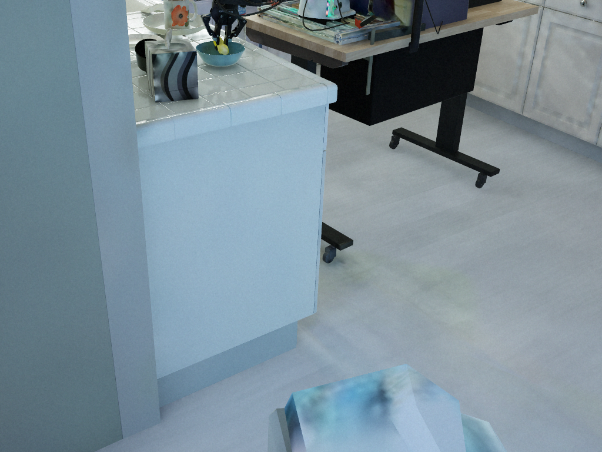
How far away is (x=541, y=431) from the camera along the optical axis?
2.183m

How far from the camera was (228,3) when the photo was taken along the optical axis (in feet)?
6.562

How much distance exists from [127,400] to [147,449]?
0.510 feet

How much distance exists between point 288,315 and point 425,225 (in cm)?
106.3

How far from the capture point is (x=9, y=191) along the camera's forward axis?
61.91 inches

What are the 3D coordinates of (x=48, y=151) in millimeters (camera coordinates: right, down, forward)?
(-548, -161, 1585)

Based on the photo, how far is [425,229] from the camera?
3.184 meters

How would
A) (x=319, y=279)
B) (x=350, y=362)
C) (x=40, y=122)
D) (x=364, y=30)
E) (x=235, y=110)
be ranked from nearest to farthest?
(x=40, y=122) → (x=235, y=110) → (x=350, y=362) → (x=364, y=30) → (x=319, y=279)

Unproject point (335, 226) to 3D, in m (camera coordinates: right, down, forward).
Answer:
(0.152, 0.004, 3.178)

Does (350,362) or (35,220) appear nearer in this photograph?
(35,220)

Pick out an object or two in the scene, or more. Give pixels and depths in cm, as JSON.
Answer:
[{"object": "tissue box", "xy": [168, 65], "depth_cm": 184.1}]

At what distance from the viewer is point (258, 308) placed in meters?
2.279

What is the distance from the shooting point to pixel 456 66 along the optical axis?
10.415ft

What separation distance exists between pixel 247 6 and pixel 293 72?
1.852 metres

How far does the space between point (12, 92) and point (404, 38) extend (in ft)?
5.202

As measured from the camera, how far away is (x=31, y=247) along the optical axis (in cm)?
166.1

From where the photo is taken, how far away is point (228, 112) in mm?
1866
